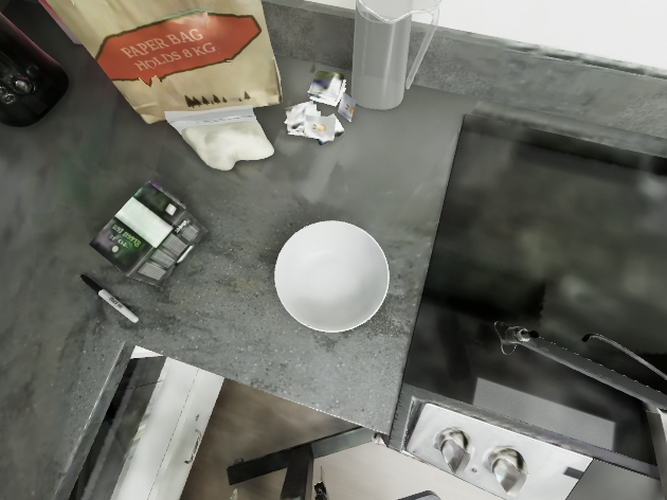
* **range to the clear plastic jug located at (x=371, y=84):** 21.4 in
* **depth order the point at (x=71, y=252) vs the point at (x=231, y=13) - farther:** the point at (x=71, y=252)
* **more remote of the point at (x=469, y=434) and the point at (x=594, y=61):** the point at (x=594, y=61)
* **the white bowl located at (x=325, y=278) range from camera:** 19.5 in
* **farther from camera (the dark box located at (x=138, y=252) vs the point at (x=604, y=67)):** the point at (x=604, y=67)
* **the point at (x=612, y=78) depth:** 20.9 in
